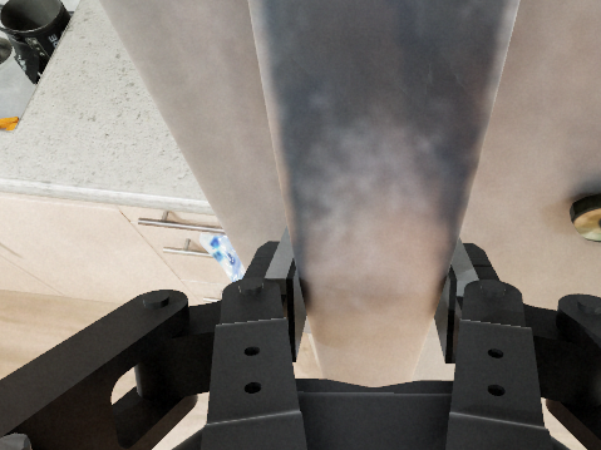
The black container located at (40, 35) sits 94.1cm from the camera.
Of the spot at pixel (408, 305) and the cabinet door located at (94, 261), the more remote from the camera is the cabinet door located at (94, 261).
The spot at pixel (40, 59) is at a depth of 98.7cm.
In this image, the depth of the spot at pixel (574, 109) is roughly 13.0cm.
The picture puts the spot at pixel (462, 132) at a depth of 7.9cm.
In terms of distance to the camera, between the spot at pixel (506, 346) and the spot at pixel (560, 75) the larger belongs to the spot at pixel (560, 75).
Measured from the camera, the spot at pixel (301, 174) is 9.0cm away.
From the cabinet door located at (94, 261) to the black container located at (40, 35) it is 48.4cm.
